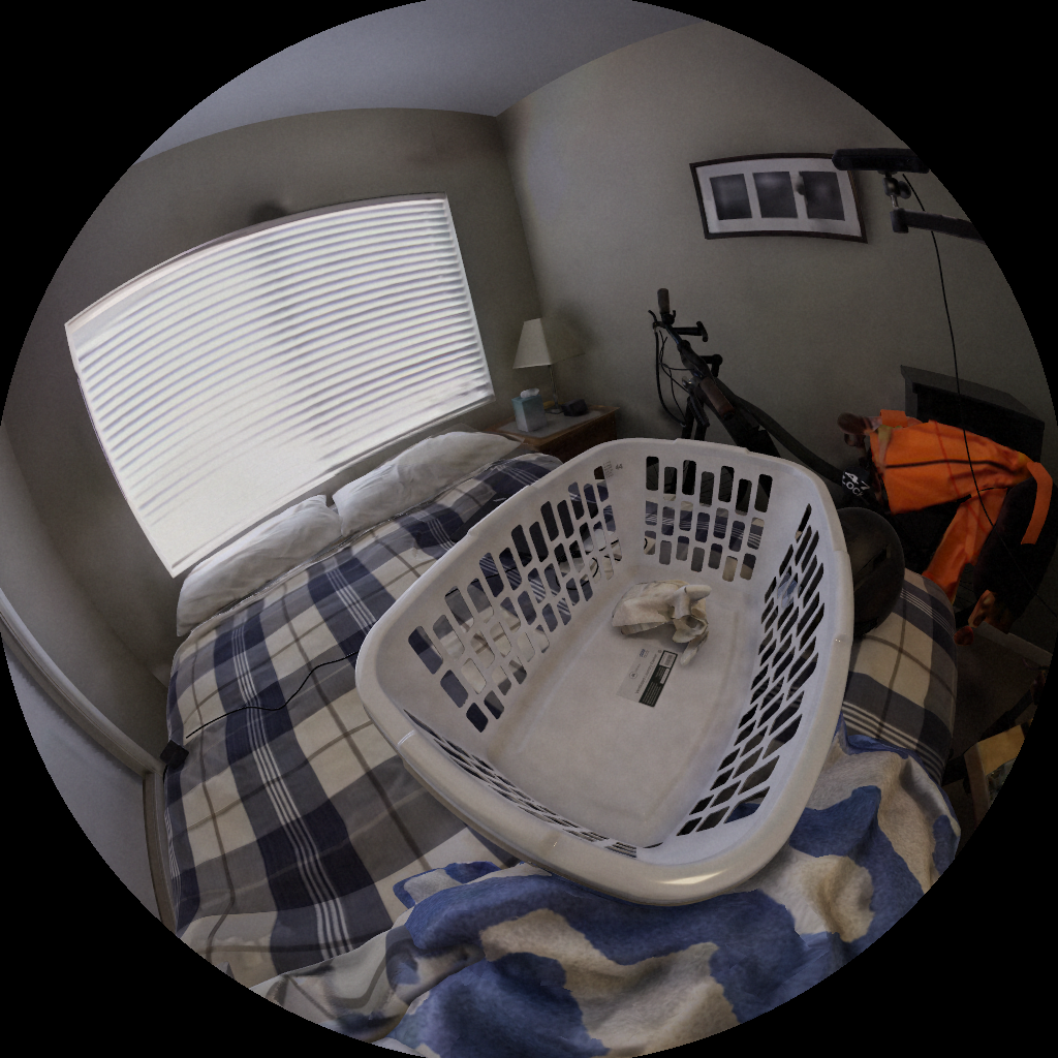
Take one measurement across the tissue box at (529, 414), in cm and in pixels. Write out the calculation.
Physical span ≈ 18.5 cm
Edges: (524, 390), (533, 429)
Span in pixels = √((533 − 524)² + (429 − 390)²) = 40 px
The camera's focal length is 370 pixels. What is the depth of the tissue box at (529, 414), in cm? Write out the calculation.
Depth = focal length × physical span ÷ span in pixels = 370 × 18.5 ÷ 40 = 171.1 cm
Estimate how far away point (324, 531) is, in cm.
102.6
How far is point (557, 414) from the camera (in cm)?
180.8
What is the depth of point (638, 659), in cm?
53.3
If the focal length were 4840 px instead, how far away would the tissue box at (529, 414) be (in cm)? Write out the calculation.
Depth = focal length × physical span ÷ span in pixels = 4840 × 18.5 ÷ 40 = 2238.5 cm
